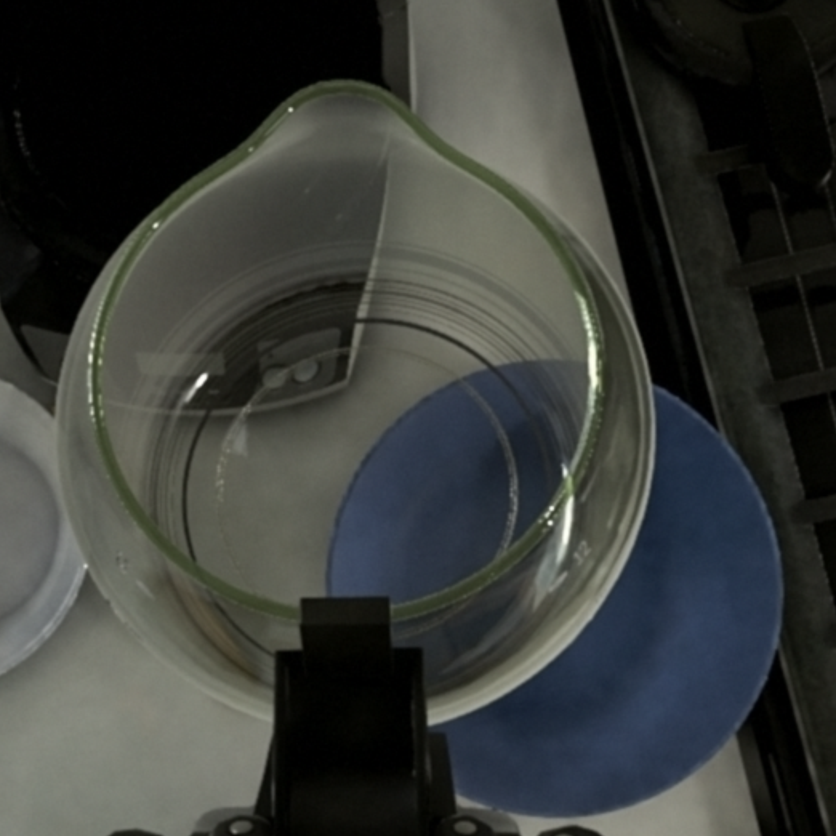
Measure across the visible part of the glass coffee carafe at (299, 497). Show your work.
Actual span ≈ 12.4 cm
Opposite edges: (62, 364), (567, 647)
Span in the image = √((567 − 62)² + (647 − 364)²) = 579 px
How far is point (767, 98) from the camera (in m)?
0.370
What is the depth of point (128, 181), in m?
0.362
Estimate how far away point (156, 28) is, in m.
0.367
